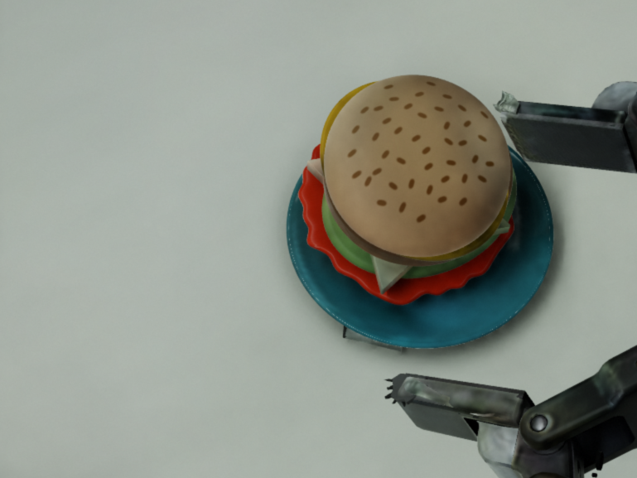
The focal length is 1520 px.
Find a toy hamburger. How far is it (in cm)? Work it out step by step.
Position in the image: (417, 165)
Edges: (351, 278), (473, 95)
Span in pixels = sqrt((473 - 351)^2 + (278 - 95)^2) = 220 px
Physical span: about 8.0 cm
Depth = focal length * physical span / span in pixels = 1520 * 8.0 / 220 = 55.3 cm
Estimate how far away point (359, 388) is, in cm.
55.3
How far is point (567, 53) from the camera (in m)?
0.617
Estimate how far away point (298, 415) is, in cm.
54.7
